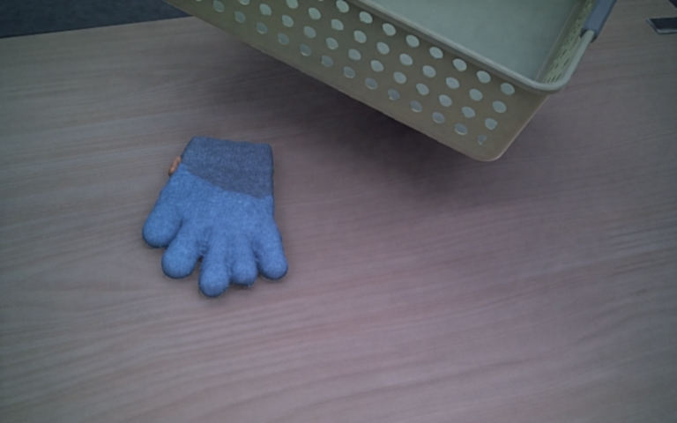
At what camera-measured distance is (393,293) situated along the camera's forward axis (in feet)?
2.465

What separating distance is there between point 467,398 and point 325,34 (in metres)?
0.224

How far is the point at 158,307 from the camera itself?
71.4cm

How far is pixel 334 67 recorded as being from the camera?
0.747 m

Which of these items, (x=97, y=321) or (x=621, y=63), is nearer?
(x=97, y=321)

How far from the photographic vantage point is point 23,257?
72.7 centimetres

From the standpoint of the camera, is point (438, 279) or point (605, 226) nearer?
point (438, 279)

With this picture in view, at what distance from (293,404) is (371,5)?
0.222 metres

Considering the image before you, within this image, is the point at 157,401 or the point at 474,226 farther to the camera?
the point at 474,226

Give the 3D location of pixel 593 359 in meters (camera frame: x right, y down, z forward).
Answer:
(0.149, 0.087, 0.736)

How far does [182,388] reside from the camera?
67.4cm

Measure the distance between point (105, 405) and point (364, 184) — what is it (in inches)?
9.63

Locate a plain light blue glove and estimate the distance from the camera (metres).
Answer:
(220, 211), 0.758 metres

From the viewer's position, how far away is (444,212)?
81.2 cm

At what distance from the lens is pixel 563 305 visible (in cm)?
76.5

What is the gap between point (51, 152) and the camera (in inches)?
31.37

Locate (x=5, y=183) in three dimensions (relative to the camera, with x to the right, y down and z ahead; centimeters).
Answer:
(-20.4, -1.7, 77.0)

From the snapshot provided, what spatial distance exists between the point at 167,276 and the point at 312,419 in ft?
0.421
